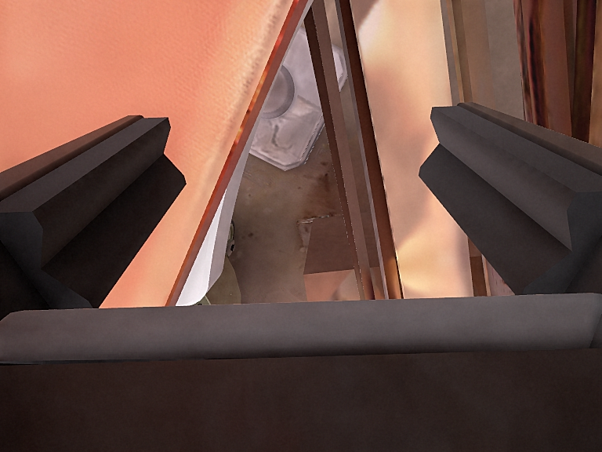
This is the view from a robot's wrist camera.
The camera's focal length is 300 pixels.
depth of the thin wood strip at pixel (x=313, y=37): 278 mm
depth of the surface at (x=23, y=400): 19 mm
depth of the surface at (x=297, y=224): 855 mm
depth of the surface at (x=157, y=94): 130 mm
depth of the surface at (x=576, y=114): 164 mm
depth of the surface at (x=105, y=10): 123 mm
